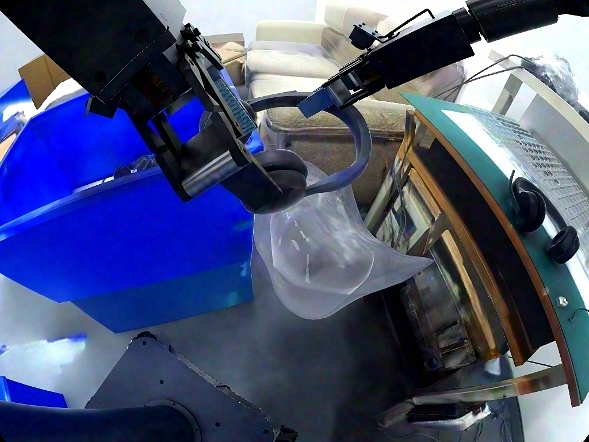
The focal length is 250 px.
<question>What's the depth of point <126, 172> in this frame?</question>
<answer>72.6 cm</answer>
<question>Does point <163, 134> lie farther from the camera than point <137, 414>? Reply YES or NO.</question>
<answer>NO</answer>
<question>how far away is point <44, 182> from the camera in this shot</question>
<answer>53.1 cm</answer>
